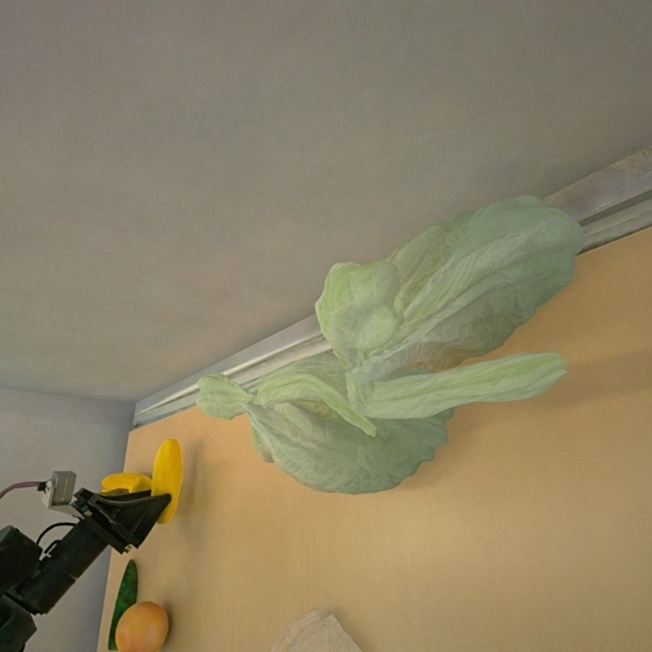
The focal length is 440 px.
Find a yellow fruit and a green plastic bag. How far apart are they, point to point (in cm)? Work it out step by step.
Yellow fruit: pixel (167, 455), depth ≈ 73.1 cm
Green plastic bag: pixel (435, 277), depth ≈ 33.5 cm
Gap in the image plane ≈ 42.9 cm
Depth gap = 73.1 - 33.5 = 39.6 cm
Distance = √(gap in the image plane² + depth gap²) = √(42.9² + 39.6²) = 58.4 cm
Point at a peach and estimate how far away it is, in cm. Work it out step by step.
Location: (149, 617)
Opposite edges: (117, 626), (167, 626)
Size in pixels = 167 - 117 = 50 px
True size ≈ 7.4 cm
Depth = focal length × true size / size in pixels = 440 × 7.4 / 50 = 65.1 cm
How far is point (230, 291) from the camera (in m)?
0.558
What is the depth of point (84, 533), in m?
0.625
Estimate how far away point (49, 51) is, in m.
0.262
